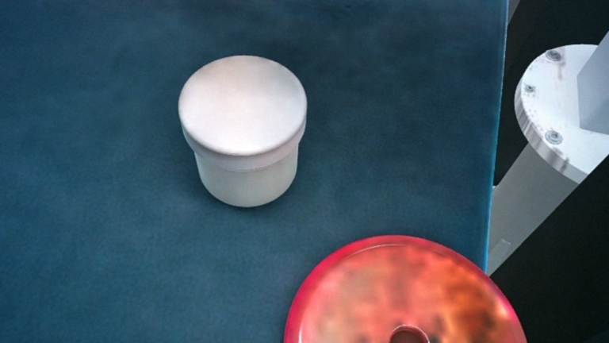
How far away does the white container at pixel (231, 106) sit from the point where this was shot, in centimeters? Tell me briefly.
I'd say 20.4cm.

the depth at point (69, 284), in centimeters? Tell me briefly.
Maybe 21.2cm.

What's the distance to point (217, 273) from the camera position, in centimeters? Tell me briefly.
Depth: 21.8cm.

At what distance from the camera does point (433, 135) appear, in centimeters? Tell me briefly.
Roughly 26.4cm from the viewpoint.

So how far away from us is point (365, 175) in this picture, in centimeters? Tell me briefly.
Depth: 24.9cm.

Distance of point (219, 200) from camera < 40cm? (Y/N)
Y

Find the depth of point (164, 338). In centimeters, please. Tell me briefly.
It's 20.2cm away.

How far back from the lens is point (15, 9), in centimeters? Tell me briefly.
About 29.9cm from the camera.

